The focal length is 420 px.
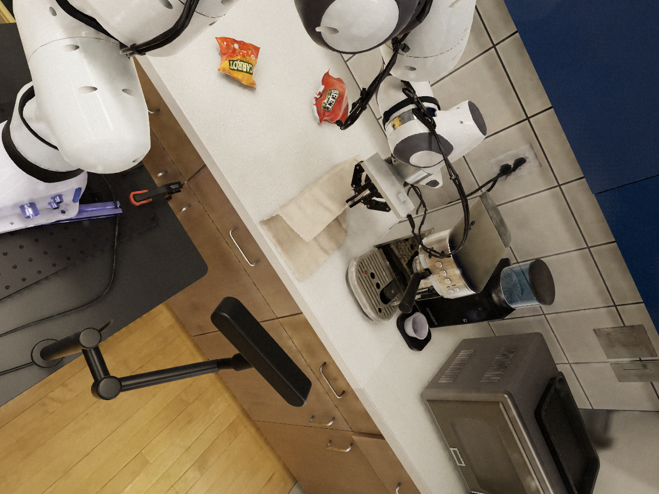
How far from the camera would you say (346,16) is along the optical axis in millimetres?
349

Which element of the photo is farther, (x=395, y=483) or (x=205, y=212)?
(x=395, y=483)

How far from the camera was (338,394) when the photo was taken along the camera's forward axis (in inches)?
47.12

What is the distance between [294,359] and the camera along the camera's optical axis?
123.7 centimetres

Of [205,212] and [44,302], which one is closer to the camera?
[44,302]

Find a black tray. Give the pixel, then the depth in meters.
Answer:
(552, 418), 1.098 meters

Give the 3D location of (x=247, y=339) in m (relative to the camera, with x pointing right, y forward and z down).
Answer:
(-0.098, 0.497, 0.110)

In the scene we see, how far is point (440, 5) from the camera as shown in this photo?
42.7 centimetres

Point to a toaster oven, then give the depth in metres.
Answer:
(493,464), 1.088 metres

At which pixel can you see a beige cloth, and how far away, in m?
(296, 235), 1.033 m

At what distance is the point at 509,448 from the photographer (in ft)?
3.392

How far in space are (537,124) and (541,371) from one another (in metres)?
0.651

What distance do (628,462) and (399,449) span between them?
70.6 centimetres

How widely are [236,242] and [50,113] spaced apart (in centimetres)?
62.2

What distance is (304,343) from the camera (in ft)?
3.810

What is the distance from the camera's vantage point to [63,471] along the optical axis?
1.299m

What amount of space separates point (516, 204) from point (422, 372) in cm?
56.5

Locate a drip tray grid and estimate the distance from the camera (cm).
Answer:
(383, 270), 114.8 cm

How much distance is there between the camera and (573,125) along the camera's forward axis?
0.740 m

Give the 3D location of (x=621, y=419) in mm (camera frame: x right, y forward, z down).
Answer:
(940, 1364, 557)

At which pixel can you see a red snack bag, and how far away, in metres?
(333,92), 1.151 metres

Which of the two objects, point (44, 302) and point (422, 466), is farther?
point (422, 466)
